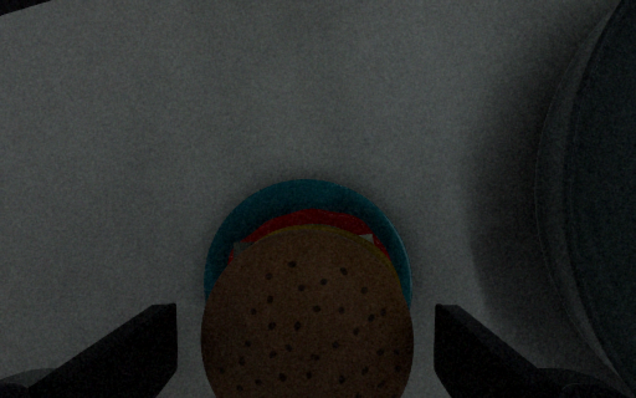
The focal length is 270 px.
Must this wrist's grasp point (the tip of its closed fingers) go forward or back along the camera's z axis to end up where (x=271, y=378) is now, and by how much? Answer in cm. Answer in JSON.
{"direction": "back", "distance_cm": 2.4}

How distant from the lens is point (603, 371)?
0.140 m

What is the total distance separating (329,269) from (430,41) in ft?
0.424

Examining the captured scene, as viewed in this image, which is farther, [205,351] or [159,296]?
[159,296]

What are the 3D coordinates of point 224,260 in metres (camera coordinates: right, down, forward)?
(-0.045, 0.029, 0.129)

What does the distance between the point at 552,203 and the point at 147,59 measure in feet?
0.656

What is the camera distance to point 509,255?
139 mm

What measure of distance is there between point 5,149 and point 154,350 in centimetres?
14.9

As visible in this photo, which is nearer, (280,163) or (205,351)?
(205,351)

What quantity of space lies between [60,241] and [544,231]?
0.770 feet

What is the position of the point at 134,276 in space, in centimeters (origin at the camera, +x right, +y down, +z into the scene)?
(-9.4, 4.0, 13.9)

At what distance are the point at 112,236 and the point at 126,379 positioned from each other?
102mm

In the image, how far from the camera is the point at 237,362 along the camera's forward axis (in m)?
0.072

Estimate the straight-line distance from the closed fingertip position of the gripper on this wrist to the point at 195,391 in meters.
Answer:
0.094

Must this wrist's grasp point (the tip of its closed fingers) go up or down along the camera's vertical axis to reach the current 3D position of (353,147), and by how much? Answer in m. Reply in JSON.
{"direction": "up", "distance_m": 0.069}

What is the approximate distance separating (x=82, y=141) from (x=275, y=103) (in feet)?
0.329

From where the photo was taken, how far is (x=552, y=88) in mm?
138

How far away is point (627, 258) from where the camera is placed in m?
0.130

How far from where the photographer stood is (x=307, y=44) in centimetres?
13.7

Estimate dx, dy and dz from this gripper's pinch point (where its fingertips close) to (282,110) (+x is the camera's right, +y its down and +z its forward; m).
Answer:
(-0.014, -0.088, 0.044)

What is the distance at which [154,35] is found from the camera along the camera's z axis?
0.137 meters

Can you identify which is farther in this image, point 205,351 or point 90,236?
point 90,236

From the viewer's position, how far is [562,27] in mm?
137

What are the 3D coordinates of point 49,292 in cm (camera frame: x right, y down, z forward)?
(-13.8, 4.8, 13.9)

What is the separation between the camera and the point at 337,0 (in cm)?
13.7
